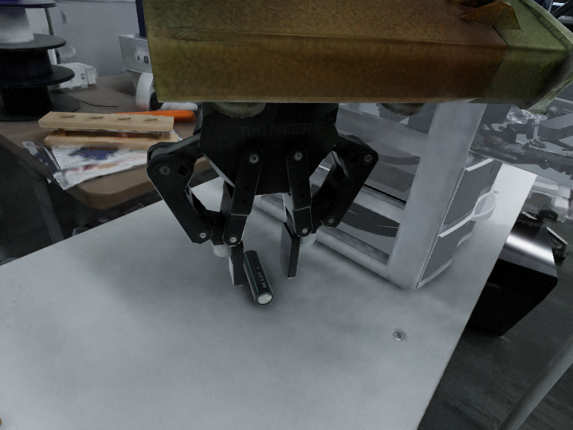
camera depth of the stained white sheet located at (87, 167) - 56.6 centimetres.
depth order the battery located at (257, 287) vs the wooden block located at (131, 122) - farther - The wooden block.
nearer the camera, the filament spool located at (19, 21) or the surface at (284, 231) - The surface at (284, 231).
